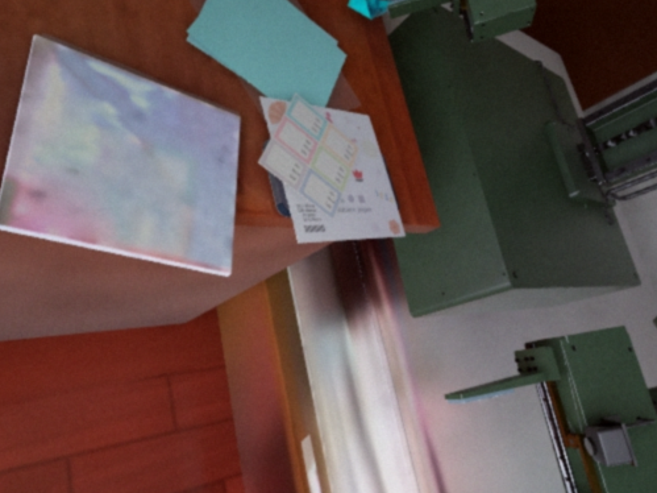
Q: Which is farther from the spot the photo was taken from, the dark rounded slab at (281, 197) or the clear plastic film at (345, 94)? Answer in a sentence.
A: Comparing the clear plastic film at (345, 94) and the dark rounded slab at (281, 197), the more distant object is the clear plastic film.
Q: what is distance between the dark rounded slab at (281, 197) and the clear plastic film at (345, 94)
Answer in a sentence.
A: distance from the dark rounded slab at (281, 197) to the clear plastic film at (345, 94) is roughly 192mm
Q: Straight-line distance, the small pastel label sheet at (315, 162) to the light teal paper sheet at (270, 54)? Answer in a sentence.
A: In the real scene, the small pastel label sheet at (315, 162) and the light teal paper sheet at (270, 54) are separated by 126mm, point to point.
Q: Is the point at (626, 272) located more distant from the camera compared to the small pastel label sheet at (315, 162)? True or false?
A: True.
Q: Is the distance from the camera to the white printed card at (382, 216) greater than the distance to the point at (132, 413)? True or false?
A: False.
